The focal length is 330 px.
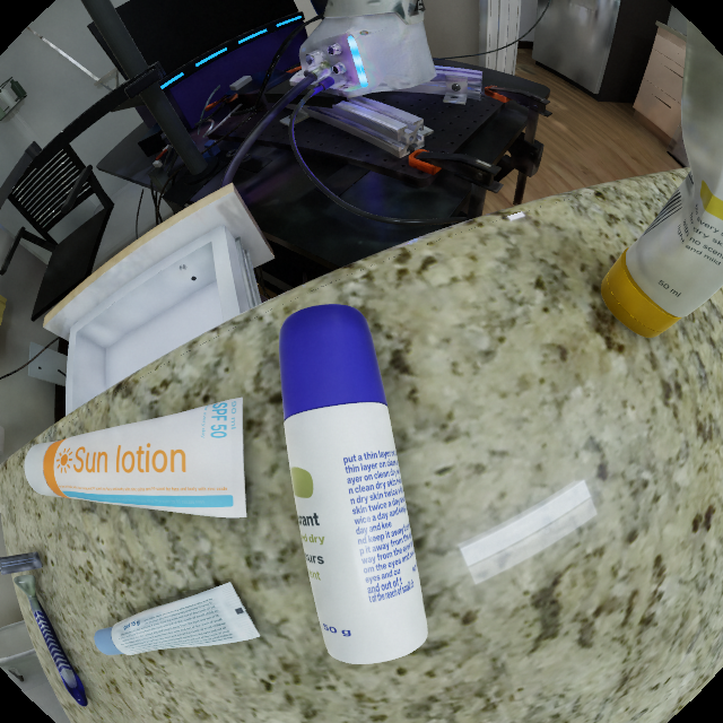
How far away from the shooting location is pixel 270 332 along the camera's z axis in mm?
153

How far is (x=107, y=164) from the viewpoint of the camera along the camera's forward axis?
57.4 centimetres

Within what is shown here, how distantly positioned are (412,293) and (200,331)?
10.10 inches

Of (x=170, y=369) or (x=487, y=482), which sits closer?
(x=487, y=482)

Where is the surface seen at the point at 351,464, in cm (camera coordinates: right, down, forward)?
(-0.3, 3.0, 9.0)

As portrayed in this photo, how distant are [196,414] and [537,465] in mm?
148

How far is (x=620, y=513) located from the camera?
0.098 m

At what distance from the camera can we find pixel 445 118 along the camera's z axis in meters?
0.357

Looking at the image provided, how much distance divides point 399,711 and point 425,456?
0.122 metres

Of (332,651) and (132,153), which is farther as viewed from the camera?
(132,153)

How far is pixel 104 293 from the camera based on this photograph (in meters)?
0.285

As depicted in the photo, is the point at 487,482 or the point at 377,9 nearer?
the point at 487,482

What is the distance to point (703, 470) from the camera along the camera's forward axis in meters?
0.092

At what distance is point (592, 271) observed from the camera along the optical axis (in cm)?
13.7

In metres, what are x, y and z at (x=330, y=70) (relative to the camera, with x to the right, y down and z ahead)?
(-0.042, -0.389, 0.313)

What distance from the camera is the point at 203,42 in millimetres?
375

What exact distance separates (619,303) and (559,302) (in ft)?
0.103
